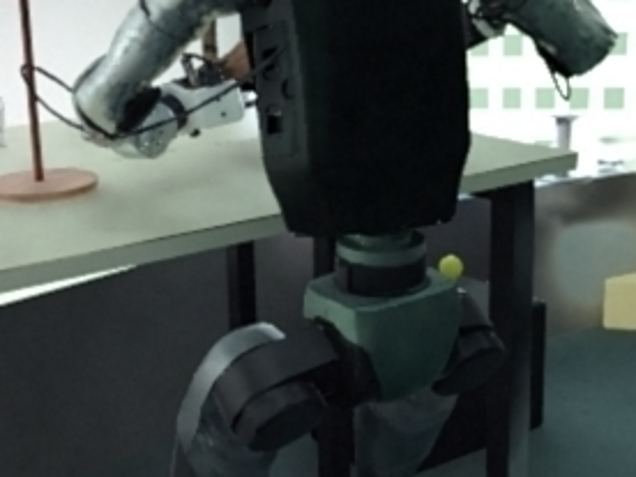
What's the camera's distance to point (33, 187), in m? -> The range from the camera to point (33, 187) is 1.28 metres.
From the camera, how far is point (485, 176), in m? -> Point (485, 176) appears at a camera distance of 1.37 metres.
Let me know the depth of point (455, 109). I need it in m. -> The photo places point (455, 109) at a depth of 1.02 metres.
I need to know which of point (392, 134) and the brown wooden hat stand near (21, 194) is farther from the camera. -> Of point (392, 134) and the brown wooden hat stand near (21, 194), the more remote from the camera is the brown wooden hat stand near (21, 194).
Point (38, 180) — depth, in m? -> The z-distance from the camera to point (38, 180) is 1.31 metres.
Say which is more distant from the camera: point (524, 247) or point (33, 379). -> Between point (524, 247) and point (33, 379), the object deeper in the scene is point (33, 379).
